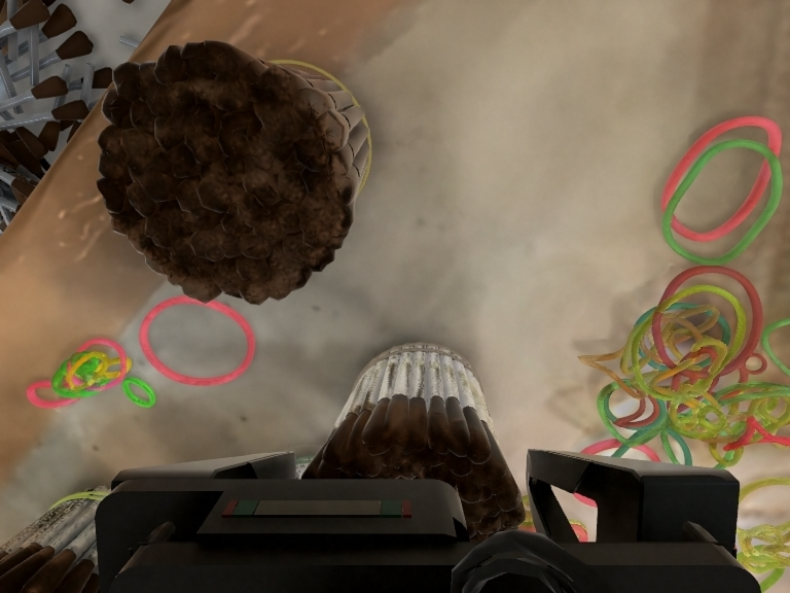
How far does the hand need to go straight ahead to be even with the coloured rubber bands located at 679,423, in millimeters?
around 22 mm

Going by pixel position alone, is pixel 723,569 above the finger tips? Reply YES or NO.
NO

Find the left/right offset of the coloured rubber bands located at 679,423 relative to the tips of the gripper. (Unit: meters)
right 0.104 m

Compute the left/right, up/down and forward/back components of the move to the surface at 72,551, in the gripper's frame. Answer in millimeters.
left 125 mm / down 33 mm / forward 7 mm

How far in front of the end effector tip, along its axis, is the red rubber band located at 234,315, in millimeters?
around 20 mm

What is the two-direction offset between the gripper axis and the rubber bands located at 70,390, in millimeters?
left 134 mm / up 21 mm

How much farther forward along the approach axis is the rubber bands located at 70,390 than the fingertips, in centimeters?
around 2.7 cm

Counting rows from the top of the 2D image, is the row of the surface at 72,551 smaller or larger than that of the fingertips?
larger

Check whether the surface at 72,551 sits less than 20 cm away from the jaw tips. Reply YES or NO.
YES

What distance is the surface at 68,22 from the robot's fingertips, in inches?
around 12.2 in

